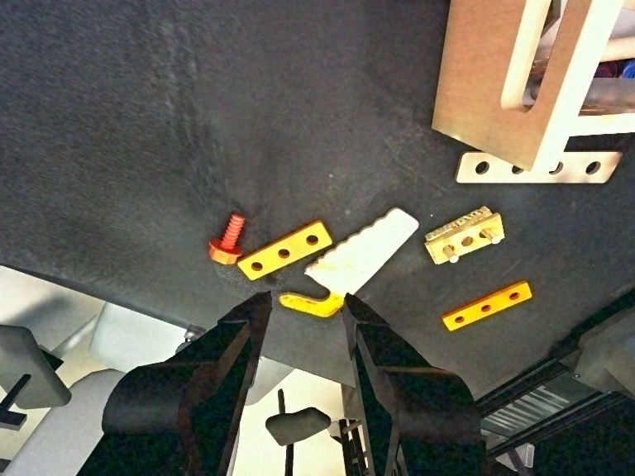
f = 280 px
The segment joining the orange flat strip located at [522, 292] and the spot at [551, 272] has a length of 0.040 meters.
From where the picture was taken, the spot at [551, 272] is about 0.337 meters away.
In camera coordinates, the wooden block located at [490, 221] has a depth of 0.274 meters.
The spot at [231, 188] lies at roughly 0.271 meters from the camera.
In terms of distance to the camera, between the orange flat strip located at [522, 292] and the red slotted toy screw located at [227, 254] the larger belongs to the orange flat strip.
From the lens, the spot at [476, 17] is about 0.171 meters away.
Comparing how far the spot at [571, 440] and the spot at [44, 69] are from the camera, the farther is the spot at [571, 440].
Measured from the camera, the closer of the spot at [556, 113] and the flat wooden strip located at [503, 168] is the spot at [556, 113].
